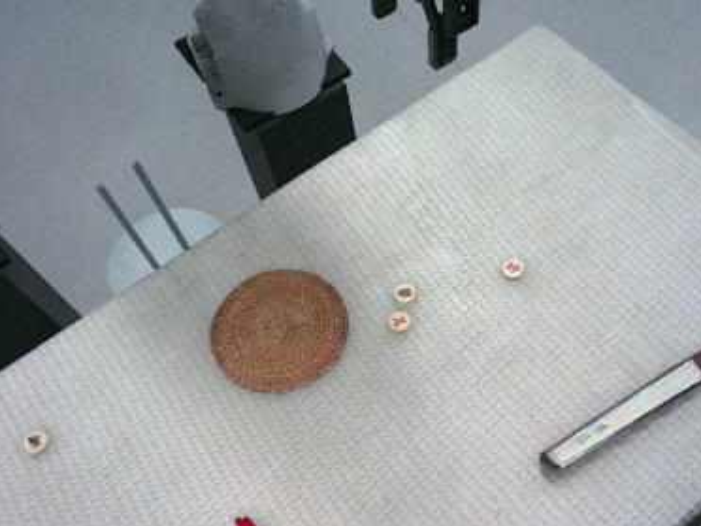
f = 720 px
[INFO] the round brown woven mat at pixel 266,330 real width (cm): 16
